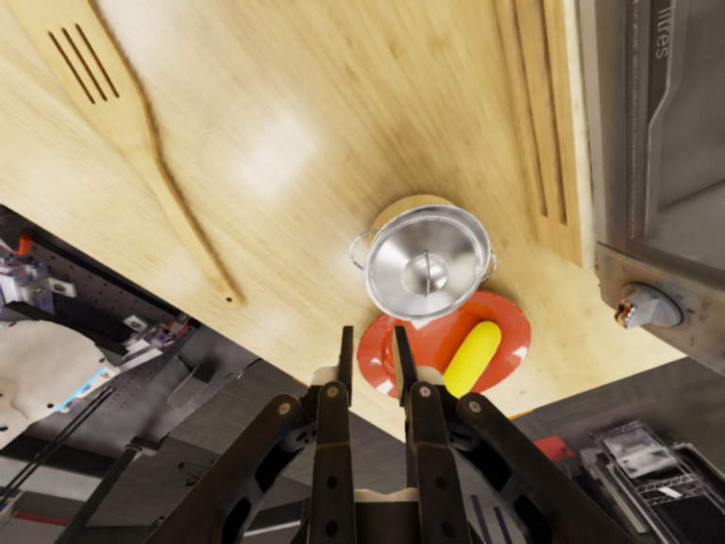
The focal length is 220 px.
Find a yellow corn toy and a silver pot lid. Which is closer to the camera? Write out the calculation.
Yellow corn toy: pixel (470, 362), depth ~ 32.2 cm
Silver pot lid: pixel (424, 270), depth ~ 22.3 cm
Depths: 22.3 < 32.2
Answer: silver pot lid
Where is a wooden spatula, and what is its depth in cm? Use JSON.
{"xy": [59, 23], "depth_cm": 16.7}
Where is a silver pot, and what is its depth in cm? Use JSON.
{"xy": [419, 201], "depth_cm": 20.8}
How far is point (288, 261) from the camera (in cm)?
28.1
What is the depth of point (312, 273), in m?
0.290
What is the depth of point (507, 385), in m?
0.422
